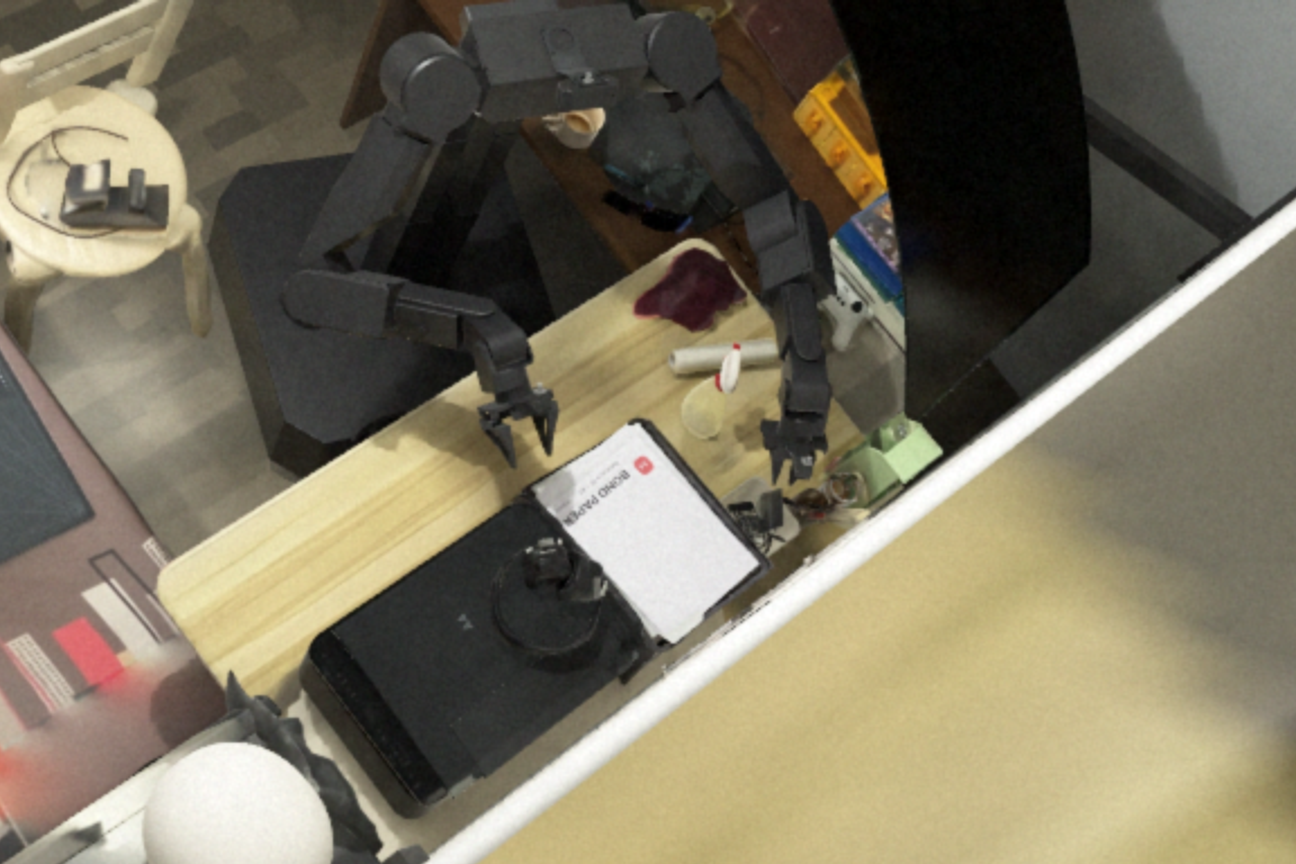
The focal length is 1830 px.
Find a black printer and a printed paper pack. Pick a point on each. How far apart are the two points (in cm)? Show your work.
Black printer: pixel (439, 649), depth ≈ 274.8 cm
Printed paper pack: pixel (660, 563), depth ≈ 289.5 cm
Gap across the image ≈ 35.6 cm
Depth gap = 289.5 − 274.8 = 14.7 cm
Total distance = √(gap across the image² + depth gap²) = √(35.6² + 14.7²) = 38.5 cm
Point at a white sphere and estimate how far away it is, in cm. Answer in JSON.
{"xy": [248, 815], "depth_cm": 227.5}
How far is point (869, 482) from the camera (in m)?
3.129
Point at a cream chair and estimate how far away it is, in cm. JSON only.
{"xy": [5, 124], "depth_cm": 321.3}
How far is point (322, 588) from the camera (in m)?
2.887
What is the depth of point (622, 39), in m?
2.764
